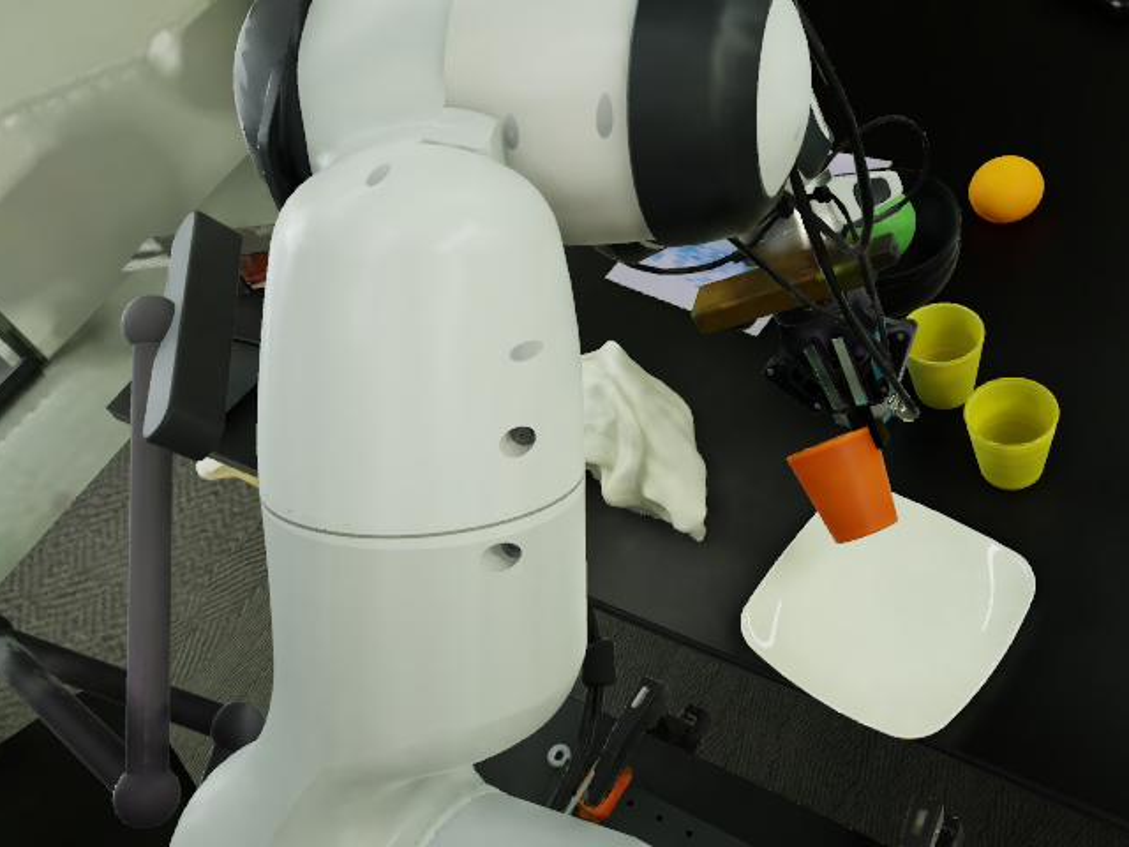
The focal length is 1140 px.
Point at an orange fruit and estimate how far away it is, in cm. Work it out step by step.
Position in the image: (997, 202)
Opposite edges: (968, 188), (1044, 188)
Apparent size = 1044 − 968 = 76 px
Real size ≈ 7.7 cm
Distance from the camera = focal length × real size ÷ apparent size = 1140 × 7.7 ÷ 76 = 115.5 cm
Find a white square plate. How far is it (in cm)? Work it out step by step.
Position in the image: (835, 623)
Opposite edges: (786, 548), (992, 671)
Apparent size = √((992 − 786)² + (671 − 548)²) = 240 px
Real size ≈ 20.9 cm
Distance from the camera = focal length × real size ÷ apparent size = 1140 × 20.9 ÷ 240 = 99.3 cm
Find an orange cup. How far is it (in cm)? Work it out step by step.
Position in the image: (851, 493)
Opposite edges: (828, 441), (866, 536)
Apparent size = √((866 − 828)² + (536 − 441)²) = 102 px
Real size ≈ 8.3 cm
Distance from the camera = focal length × real size ÷ apparent size = 1140 × 8.3 ÷ 102 = 92.8 cm
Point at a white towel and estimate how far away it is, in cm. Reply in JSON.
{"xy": [637, 466], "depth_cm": 111.6}
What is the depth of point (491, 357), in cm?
33.5
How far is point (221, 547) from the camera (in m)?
2.299
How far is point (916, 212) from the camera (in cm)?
123.1
